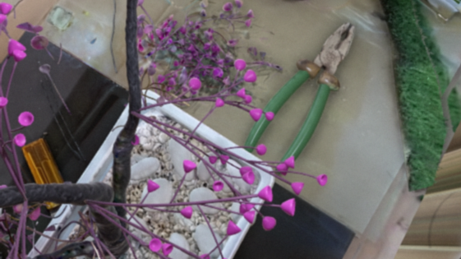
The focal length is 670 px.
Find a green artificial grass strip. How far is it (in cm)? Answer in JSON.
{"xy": [429, 127], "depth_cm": 72.9}
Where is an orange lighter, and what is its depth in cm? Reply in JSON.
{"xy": [41, 159], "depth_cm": 67.5}
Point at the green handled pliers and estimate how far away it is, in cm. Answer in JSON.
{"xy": [330, 51], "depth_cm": 73.2}
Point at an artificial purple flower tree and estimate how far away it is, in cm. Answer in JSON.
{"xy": [109, 198], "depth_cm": 42.2}
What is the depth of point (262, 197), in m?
0.334
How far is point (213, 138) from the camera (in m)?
0.583
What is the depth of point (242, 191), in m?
0.585
